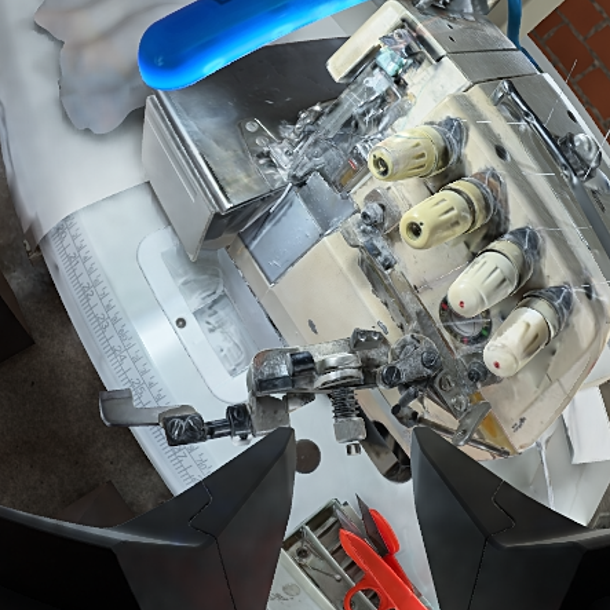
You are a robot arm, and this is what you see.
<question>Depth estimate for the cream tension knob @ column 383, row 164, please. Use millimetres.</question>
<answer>158 mm.</answer>
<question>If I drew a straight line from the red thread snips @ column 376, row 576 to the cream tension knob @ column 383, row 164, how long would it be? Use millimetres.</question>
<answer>265 mm.</answer>
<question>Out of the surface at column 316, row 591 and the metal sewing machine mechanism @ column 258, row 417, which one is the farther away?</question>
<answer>The surface at column 316, row 591.</answer>
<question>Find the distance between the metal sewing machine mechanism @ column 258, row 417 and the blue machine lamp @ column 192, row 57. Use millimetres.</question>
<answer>138 mm.</answer>
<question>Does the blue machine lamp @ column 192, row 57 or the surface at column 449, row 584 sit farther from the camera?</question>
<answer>The blue machine lamp @ column 192, row 57.</answer>
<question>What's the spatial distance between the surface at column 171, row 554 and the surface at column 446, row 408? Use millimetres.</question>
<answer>174 mm.</answer>
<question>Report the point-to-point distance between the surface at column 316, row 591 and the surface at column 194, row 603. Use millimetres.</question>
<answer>262 mm.</answer>
